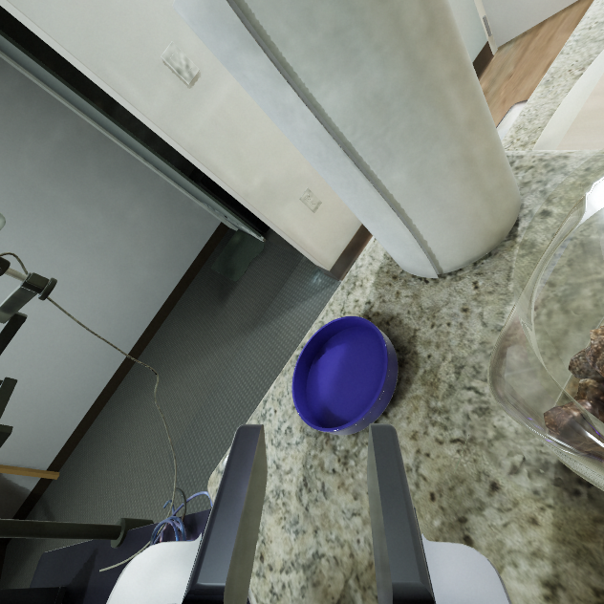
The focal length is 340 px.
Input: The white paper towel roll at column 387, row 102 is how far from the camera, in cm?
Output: Depth: 20.5 centimeters.
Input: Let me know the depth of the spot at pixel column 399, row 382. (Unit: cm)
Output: About 30.6 centimeters from the camera.
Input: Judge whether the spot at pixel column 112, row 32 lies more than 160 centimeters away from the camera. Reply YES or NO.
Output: NO
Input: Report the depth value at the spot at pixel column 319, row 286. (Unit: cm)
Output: About 204.4 centimeters.
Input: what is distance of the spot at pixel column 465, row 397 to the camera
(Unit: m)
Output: 0.261 meters from the camera.
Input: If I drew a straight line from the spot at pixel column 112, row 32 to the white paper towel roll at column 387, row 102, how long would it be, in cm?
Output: Looks like 136.2 centimeters.
